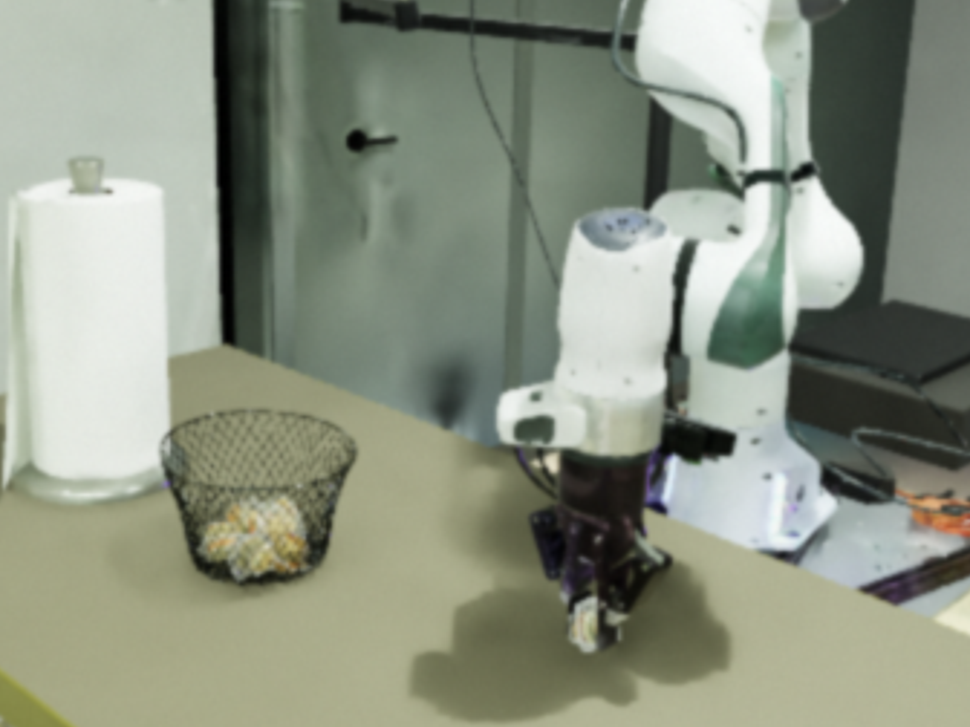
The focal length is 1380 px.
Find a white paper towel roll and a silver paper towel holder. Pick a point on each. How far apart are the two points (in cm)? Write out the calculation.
White paper towel roll: pixel (105, 287), depth ≈ 136.9 cm
Silver paper towel holder: pixel (93, 488), depth ≈ 141.0 cm
Difference across the image ≈ 20.7 cm
Depth difference = 141.0 - 136.9 = 4.1 cm
Straight-line distance = √(difference across the image² + depth difference²) = √(20.7² + 4.1²) = 21.1 cm
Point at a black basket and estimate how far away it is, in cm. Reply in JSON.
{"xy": [197, 558], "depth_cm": 126.3}
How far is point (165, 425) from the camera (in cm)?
147.4
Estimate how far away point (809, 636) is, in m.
1.22
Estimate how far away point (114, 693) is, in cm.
107.4
